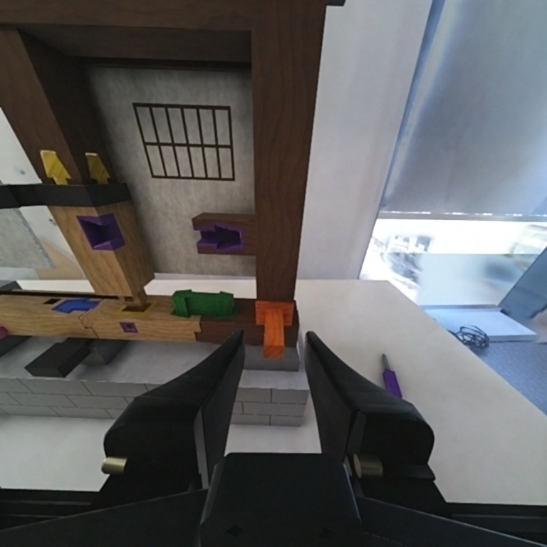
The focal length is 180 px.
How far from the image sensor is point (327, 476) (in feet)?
0.09

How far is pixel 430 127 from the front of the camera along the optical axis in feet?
2.04

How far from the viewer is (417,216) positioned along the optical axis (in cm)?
76.6

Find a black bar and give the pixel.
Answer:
(14, 193)

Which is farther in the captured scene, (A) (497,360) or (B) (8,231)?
(A) (497,360)

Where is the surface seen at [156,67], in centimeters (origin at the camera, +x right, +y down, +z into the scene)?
(-6.7, -11.8, 10.3)

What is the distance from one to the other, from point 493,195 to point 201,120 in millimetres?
1177

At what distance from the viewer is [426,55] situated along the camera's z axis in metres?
0.53

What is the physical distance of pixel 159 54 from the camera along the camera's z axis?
9.1cm

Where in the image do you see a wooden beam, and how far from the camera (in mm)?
(159, 318), 156 mm

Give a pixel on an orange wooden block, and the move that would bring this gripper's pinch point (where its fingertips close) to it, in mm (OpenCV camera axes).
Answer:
(272, 347), offset (-2, 1, -5)

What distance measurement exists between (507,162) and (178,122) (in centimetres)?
116.6

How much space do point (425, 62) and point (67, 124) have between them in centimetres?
90.3

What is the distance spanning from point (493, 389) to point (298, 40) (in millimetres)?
419

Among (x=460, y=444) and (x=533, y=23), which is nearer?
(x=460, y=444)

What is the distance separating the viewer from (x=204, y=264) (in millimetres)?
168

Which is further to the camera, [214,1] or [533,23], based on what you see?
[533,23]

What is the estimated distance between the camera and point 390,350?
0.959ft

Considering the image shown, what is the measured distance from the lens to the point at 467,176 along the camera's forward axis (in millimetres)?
705

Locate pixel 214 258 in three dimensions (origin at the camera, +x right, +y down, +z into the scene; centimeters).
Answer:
(-5.5, -1.4, 16.4)
